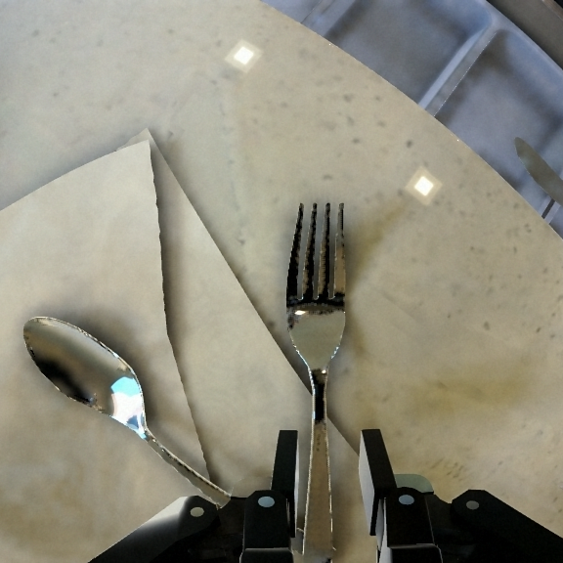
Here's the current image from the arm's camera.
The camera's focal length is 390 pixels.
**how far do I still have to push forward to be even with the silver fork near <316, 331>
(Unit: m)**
0.033

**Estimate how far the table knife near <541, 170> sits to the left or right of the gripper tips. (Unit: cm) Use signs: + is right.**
+18.0

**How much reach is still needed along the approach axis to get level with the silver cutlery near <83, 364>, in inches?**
1.0

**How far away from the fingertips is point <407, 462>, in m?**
0.068

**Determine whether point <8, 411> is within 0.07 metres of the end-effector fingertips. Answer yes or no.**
no

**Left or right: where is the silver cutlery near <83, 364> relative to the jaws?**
left

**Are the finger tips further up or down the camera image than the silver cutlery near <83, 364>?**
down

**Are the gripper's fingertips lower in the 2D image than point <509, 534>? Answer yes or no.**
no

